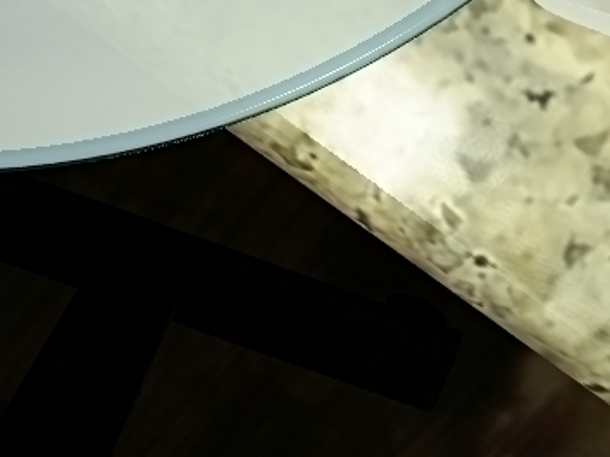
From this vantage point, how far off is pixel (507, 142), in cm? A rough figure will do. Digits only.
31
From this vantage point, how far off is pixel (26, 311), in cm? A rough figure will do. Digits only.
139
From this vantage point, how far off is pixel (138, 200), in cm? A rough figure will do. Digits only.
133
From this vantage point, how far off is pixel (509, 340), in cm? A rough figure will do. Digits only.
135
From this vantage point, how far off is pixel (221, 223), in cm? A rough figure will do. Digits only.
133
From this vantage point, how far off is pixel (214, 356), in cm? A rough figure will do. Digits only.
139
